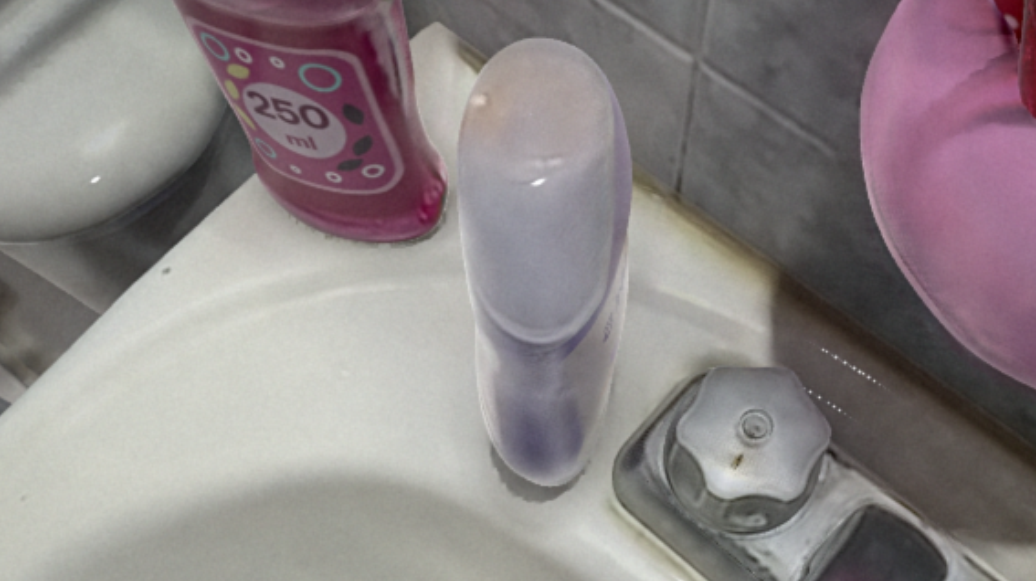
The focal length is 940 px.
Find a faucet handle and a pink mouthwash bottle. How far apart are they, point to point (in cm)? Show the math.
Faucet handle: pixel (750, 415), depth: about 25.9 cm
Pink mouthwash bottle: pixel (298, 66), depth: about 25.7 cm
Offset in the image plane: about 15.6 cm
Depth offset = 25.9 - 25.7 = 0.2 cm
Straight-line distance = sqrt(offset in the image plane^2 + depth offset^2) = sqrt(15.6^2 + 0.2^2) = 15.6 cm
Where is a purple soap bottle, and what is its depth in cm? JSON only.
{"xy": [552, 101], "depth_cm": 17.6}
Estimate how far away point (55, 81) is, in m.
0.49
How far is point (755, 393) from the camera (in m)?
0.26
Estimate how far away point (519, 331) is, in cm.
19.5
